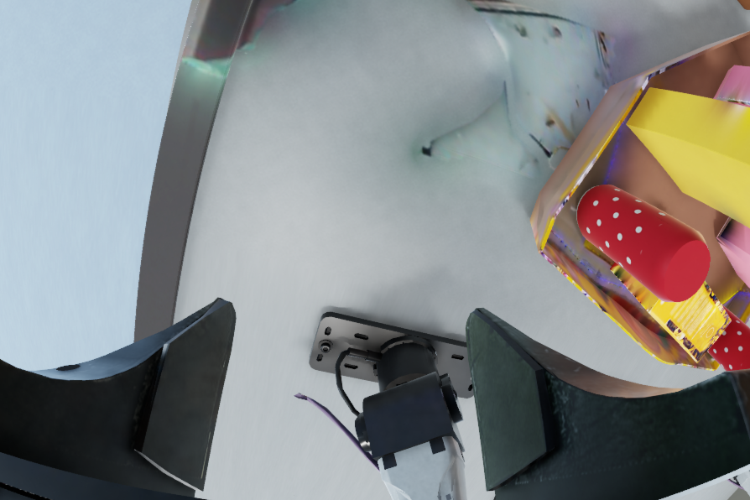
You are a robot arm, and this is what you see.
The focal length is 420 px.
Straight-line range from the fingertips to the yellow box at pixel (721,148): 27.7 cm.
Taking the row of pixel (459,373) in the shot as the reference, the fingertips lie above it.
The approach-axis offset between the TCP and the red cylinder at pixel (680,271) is 6.7 cm.
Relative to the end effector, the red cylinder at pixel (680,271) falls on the right.
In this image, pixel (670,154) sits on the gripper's right.
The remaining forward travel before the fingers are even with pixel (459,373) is 11.4 cm.
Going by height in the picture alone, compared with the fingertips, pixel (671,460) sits lower.
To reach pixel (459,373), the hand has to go right.
